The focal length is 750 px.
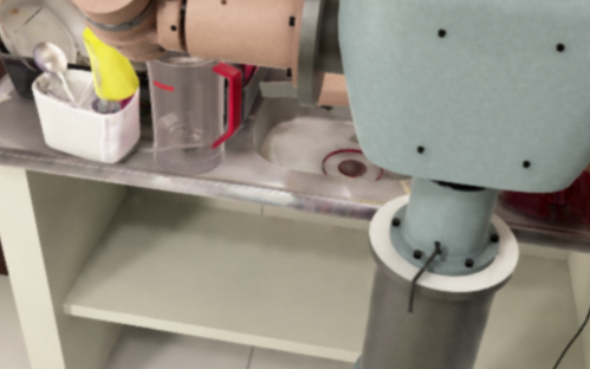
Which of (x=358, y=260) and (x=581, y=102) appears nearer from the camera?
(x=581, y=102)

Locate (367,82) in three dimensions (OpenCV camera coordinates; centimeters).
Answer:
(7.0, -9.9, 72.6)

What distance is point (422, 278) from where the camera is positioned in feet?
2.873

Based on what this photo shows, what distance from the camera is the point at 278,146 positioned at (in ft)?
5.292

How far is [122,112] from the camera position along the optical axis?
4.267ft

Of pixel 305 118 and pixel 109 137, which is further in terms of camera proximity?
pixel 305 118

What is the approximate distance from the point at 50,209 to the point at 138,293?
0.311 metres

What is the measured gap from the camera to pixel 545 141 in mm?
722

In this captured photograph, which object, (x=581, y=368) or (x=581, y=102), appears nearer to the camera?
(x=581, y=102)

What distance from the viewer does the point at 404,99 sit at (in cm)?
72.2

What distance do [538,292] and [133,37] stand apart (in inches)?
54.30

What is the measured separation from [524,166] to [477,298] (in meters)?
0.223

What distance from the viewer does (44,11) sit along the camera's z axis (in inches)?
64.14

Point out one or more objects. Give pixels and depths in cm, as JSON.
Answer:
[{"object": "spoon", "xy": [49, 64], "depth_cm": 140.4}, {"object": "clear jug", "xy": [173, 77], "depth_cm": 123.6}]

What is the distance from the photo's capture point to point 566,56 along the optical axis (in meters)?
0.664

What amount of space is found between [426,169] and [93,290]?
122.0 cm

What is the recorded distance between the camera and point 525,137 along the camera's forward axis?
28.44 inches

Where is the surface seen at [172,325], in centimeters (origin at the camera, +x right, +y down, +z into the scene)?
(-28.2, 32.4, 173.0)
